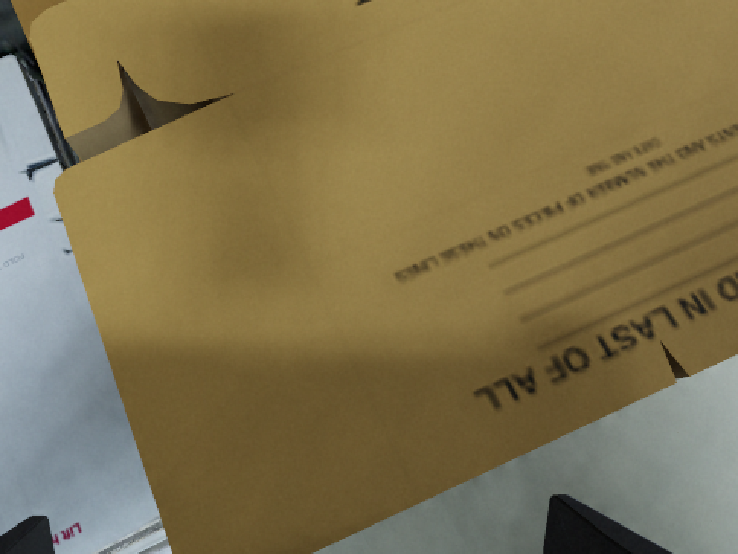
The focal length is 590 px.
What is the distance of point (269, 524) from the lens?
119 millimetres

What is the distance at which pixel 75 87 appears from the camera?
0.467 feet

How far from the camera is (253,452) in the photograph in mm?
122

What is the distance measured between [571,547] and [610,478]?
0.131 meters

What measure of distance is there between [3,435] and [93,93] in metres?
0.584

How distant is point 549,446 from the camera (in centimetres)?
22.4

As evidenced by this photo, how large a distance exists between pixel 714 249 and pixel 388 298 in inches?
2.87

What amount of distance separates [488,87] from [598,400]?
78mm

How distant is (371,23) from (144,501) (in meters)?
0.567

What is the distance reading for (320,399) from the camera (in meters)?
0.127

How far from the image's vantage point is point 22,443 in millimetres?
580

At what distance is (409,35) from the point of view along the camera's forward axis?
0.155 meters

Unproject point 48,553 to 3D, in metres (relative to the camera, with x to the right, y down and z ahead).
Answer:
(-0.058, 0.050, 0.100)

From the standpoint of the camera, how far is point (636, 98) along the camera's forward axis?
155 mm

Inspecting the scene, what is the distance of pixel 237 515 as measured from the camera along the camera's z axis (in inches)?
4.67

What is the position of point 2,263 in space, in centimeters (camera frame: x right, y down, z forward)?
(-43.4, -1.5, 63.1)

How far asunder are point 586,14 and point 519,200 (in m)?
0.057

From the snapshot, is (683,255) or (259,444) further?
(683,255)

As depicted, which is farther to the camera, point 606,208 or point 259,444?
point 606,208

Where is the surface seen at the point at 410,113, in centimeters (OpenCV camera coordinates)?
(0.9, -4.1, 14.9)
